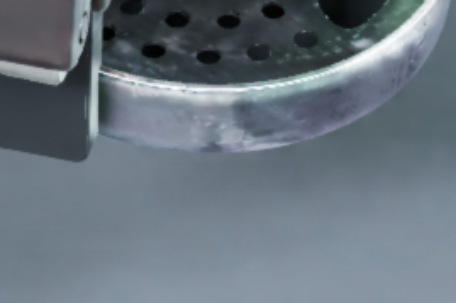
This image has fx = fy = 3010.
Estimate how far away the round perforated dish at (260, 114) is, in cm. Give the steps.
Real size ~ 5.9 cm
Edges: (98, 125), (427, 58)
Size in pixels = sqrt((427 - 98)**2 + (125 - 58)**2) = 336 px
Distance from the camera = focal length * real size / size in pixels = 3010 * 5.9 / 336 = 52.9 cm
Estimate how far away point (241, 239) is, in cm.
59.5
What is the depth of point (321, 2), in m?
0.535
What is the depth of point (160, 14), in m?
0.512
